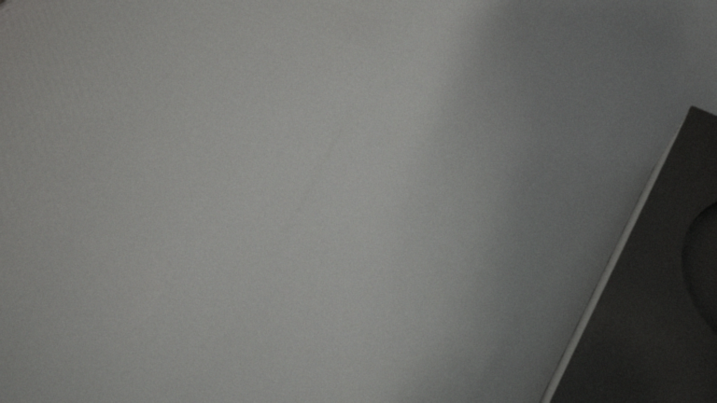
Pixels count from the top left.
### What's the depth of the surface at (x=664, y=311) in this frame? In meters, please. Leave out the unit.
0.264

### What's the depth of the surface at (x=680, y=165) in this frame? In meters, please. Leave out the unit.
0.299

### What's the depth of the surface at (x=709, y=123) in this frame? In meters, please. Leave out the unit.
0.311

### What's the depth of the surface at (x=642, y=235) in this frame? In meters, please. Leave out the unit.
0.281

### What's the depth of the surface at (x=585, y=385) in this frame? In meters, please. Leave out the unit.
0.249

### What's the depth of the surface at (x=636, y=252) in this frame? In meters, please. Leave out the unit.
0.277

